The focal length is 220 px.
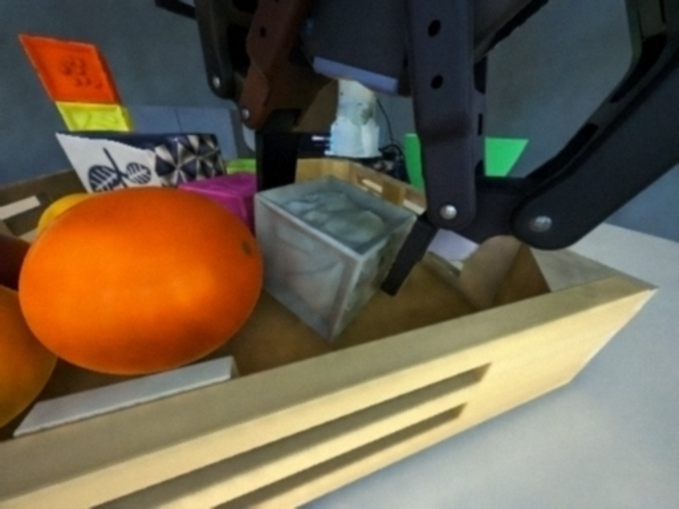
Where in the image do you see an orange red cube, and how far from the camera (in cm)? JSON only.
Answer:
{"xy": [64, 73], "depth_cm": 23.9}

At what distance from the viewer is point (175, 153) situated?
0.163 meters

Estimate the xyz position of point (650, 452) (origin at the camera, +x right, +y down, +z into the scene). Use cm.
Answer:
(10.9, 6.9, 7.7)

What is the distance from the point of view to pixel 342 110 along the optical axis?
0.631m

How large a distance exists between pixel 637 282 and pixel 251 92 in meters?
0.149

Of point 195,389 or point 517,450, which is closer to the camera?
point 195,389

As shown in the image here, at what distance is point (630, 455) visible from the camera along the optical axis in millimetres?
77

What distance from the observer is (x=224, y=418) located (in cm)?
3.5

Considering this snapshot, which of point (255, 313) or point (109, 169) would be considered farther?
point (109, 169)

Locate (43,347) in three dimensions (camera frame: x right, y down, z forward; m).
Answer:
(-0.098, 0.031, 0.073)

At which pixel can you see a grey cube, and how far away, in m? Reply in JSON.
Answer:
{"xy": [322, 220], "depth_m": 0.094}

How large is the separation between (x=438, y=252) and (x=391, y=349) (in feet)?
0.133

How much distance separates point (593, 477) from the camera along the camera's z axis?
0.071m

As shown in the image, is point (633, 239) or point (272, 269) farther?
point (633, 239)

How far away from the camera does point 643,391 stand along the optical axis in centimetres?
9.6

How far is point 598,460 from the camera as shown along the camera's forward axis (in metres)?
0.075

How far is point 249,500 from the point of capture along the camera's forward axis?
0.054 m

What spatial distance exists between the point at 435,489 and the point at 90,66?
454mm

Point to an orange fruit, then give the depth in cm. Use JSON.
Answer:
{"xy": [120, 256], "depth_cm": 6.0}

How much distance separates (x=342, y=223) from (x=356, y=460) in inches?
3.02
